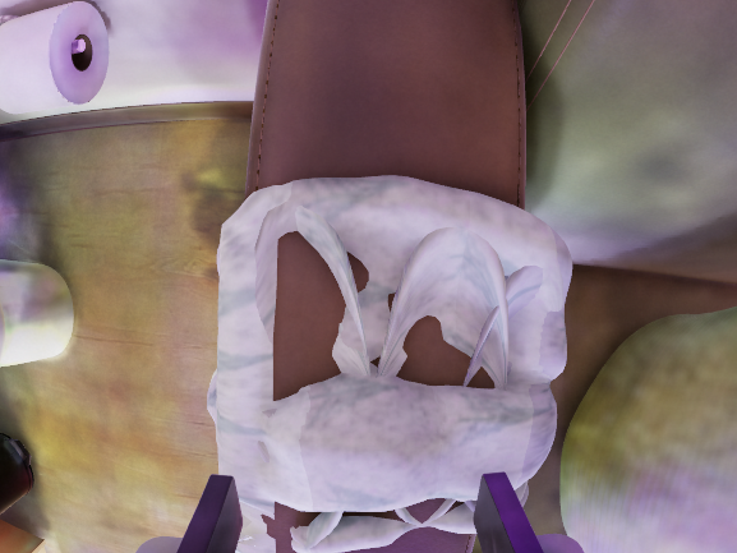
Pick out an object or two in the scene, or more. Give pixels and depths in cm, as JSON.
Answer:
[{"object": "toilet paper roll", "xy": [50, 72], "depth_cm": 28.9}]

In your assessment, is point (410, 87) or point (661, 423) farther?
point (661, 423)

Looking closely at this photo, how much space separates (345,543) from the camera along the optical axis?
0.136 m

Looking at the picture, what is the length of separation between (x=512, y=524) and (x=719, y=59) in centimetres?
16.5

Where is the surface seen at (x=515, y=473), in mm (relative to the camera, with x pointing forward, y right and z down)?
(137, 55, 72)

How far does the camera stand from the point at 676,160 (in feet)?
0.528

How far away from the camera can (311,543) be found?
0.137m

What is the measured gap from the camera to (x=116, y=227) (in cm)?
81.5

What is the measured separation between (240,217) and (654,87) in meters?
0.162

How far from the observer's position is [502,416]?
133 millimetres

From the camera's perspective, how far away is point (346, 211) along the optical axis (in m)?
0.128

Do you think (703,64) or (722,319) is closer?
(703,64)

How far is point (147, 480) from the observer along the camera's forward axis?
2.805ft

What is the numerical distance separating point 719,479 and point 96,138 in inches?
44.95

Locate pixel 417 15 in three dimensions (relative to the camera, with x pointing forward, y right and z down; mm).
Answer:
(130, 18, -93)

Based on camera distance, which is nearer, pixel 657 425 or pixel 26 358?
pixel 657 425

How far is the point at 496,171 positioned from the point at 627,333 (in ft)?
1.198

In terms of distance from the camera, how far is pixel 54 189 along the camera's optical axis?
0.803 meters
